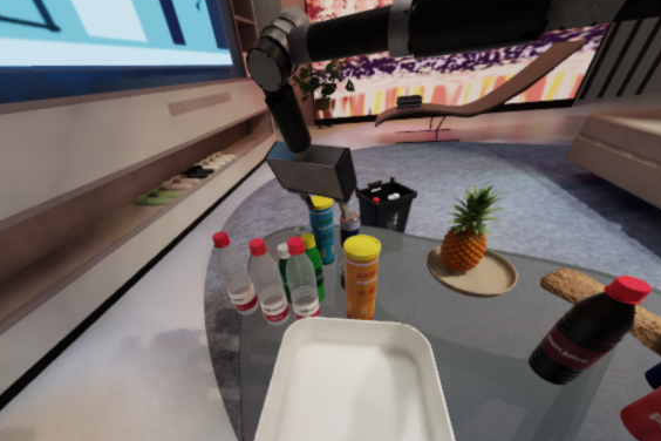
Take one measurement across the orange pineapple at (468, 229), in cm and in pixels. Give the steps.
Real span ≈ 20.4 cm
Opposite edges: (452, 269), (486, 188)
Span in the image = √((486 - 452)² + (269 - 188)²) = 88 px
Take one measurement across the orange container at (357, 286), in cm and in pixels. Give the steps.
Real span ≈ 6.3 cm
Opposite edges: (344, 286), (376, 286)
Span in the image = 376 - 344 = 32 px
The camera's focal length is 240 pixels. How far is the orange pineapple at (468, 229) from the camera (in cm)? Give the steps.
Distance from the camera = focal length × real span / span in the image = 240 × 20.4 / 88 = 55.6 cm
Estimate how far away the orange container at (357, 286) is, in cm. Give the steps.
Distance from the camera = focal length × real span / span in the image = 240 × 6.3 / 32 = 47.2 cm
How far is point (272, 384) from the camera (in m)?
0.381
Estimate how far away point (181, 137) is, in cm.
164.7
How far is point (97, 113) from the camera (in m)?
1.133
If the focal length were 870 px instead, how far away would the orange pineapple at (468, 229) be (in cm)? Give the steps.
Distance from the camera = focal length × real span / span in the image = 870 × 20.4 / 88 = 201.7 cm
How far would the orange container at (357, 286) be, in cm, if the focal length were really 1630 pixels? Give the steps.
Distance from the camera = focal length × real span / span in the image = 1630 × 6.3 / 32 = 320.9 cm
